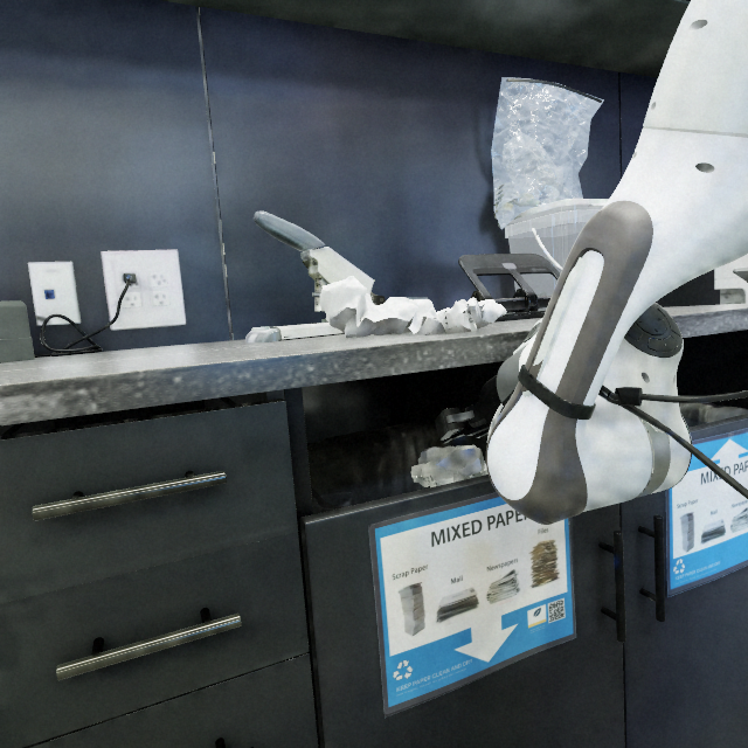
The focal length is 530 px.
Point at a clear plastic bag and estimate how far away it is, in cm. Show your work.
Position in the image: (548, 161)
Endpoints: (491, 149), (582, 163)
Span in the image = √((582 − 491)² + (163 − 149)²) = 92 px
Real span ≈ 22.4 cm
Distance = focal length × real span / span in the image = 530 × 22.4 / 92 = 129.0 cm
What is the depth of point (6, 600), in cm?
45.0
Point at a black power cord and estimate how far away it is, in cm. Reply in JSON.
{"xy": [91, 350], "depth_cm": 96.4}
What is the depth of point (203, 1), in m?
1.023
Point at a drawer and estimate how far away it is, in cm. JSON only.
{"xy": [224, 628], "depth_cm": 49.0}
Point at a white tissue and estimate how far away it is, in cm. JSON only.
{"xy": [351, 312], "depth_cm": 74.8}
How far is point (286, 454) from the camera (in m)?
0.540
